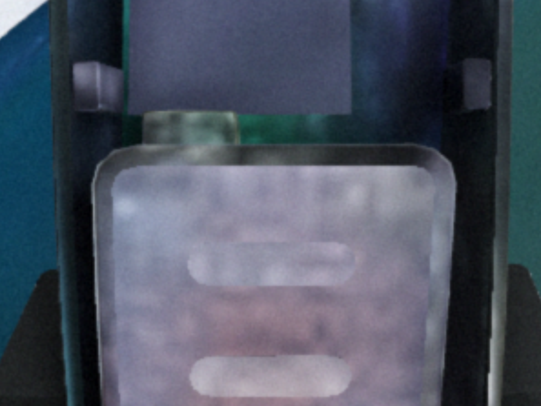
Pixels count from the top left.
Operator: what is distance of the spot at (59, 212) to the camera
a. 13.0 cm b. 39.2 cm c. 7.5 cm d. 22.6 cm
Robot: c.
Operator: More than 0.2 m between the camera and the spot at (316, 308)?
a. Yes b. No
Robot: b.
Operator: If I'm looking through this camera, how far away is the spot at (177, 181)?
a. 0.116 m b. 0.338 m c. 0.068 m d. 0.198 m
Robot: c.
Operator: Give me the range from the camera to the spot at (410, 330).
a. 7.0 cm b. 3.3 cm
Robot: a.
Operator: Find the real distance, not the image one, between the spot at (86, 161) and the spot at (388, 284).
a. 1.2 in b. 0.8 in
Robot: a.
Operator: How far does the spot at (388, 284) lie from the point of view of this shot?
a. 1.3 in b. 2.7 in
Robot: b.
